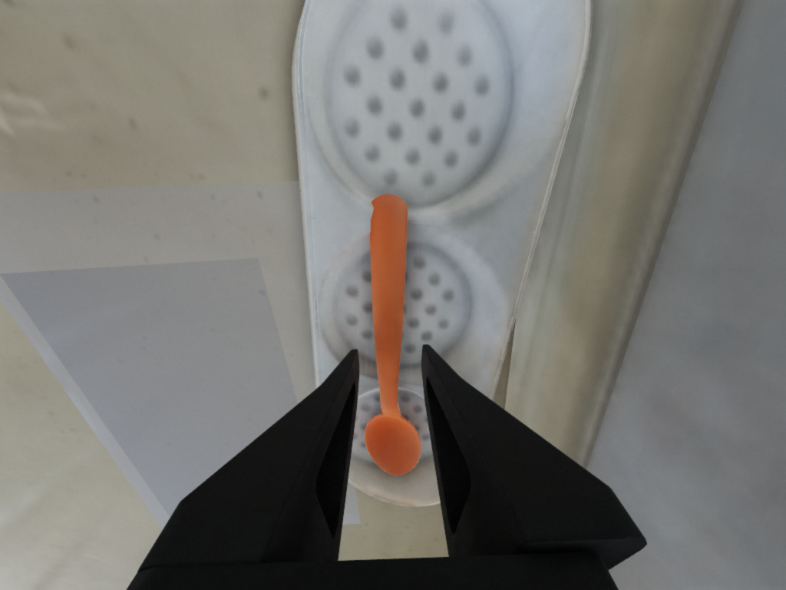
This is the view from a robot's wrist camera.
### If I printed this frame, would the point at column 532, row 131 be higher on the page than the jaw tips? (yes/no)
Yes.

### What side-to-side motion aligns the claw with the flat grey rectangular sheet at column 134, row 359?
Left: 136 millimeters.

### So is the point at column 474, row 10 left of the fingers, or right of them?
Right.

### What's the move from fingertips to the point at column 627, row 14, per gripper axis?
Right: 70 millimeters, up: 120 millimeters, forward: 12 millimeters.

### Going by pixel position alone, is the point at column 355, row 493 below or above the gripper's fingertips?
Below.

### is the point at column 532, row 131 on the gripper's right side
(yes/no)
Yes.

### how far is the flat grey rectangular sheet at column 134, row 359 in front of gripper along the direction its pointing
9 millimeters.

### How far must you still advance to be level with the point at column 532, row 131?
17 millimeters.

